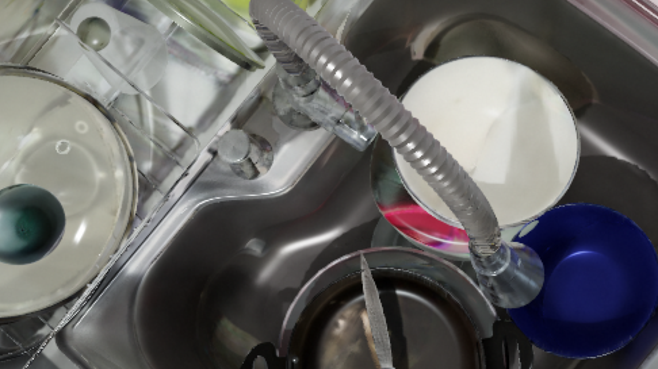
Estimate the camera's range to the short grey cylinder at 241,156. I need it in centimetres. Approximately 75.4 cm
Estimate the camera's range to the point at 351,162. I need it in centimetres. Approximately 94.0 cm
Estimate the camera's range to the point at 530,198. I need it in centimetres. Approximately 84.9 cm
